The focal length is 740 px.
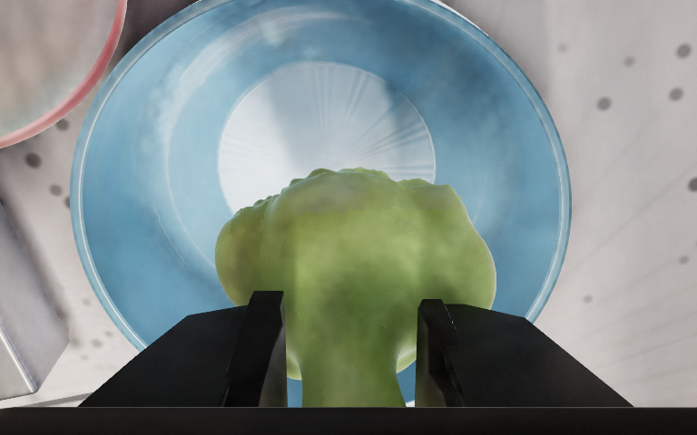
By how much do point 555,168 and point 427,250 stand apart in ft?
0.092

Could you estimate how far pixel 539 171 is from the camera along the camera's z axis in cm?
11.9

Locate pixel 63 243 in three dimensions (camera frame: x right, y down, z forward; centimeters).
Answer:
(-5.6, 0.5, 14.5)

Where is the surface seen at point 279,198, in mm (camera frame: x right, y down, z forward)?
(-9, -3, 95)

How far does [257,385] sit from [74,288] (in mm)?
94

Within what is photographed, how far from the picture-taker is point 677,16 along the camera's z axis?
0.125m

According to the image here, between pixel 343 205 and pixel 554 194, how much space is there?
0.130ft

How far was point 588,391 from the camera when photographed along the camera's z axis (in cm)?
6.7

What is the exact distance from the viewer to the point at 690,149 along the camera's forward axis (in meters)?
0.135

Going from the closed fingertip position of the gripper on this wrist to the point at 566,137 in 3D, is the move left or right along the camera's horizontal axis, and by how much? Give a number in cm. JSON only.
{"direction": "right", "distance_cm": 3.9}

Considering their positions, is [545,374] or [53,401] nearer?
[545,374]

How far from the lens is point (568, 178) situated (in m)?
0.109

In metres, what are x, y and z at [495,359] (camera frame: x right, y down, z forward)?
(0.015, 0.014, 0.075)

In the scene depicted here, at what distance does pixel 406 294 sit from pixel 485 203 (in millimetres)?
47

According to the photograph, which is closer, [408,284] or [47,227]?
[408,284]

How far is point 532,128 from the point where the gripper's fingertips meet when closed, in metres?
0.049

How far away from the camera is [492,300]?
0.321 feet

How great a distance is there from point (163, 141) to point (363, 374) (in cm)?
6.6

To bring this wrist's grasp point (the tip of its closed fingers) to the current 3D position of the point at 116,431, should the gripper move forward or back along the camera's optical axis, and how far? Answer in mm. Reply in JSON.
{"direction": "back", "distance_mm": 72}

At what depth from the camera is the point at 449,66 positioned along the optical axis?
0.123m

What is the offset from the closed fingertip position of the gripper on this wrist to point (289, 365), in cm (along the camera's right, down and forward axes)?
(-0.9, 0.1, 0.8)

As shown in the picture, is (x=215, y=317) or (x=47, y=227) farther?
(x=47, y=227)

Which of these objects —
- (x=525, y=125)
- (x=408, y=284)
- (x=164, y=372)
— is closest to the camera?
(x=164, y=372)

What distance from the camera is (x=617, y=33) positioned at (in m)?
0.126

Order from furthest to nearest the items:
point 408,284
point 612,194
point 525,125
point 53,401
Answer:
point 53,401, point 612,194, point 525,125, point 408,284

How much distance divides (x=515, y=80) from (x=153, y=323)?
73 mm

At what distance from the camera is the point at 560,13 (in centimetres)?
12.5
